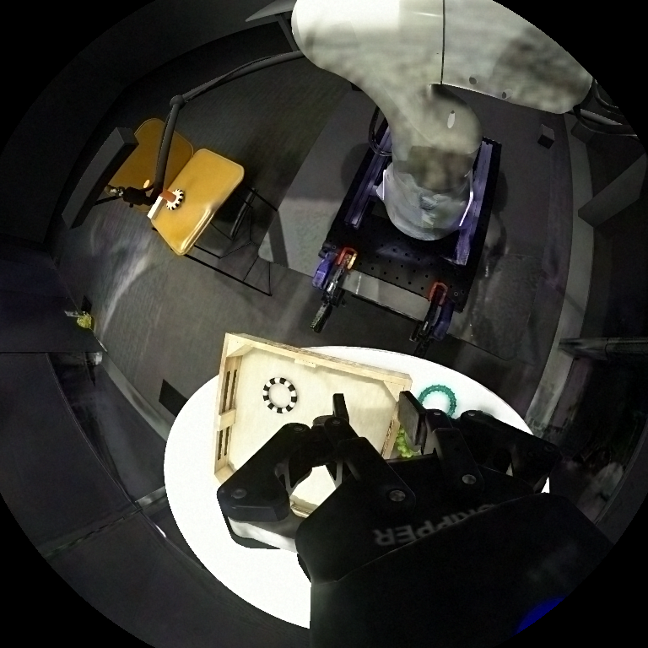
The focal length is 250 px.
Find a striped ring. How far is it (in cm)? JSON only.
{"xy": [283, 380], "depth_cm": 38.8}
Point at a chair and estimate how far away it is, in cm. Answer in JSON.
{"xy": [196, 208], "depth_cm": 87.3}
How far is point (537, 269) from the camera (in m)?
0.382
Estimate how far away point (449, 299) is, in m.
0.407
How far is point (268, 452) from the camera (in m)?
0.089
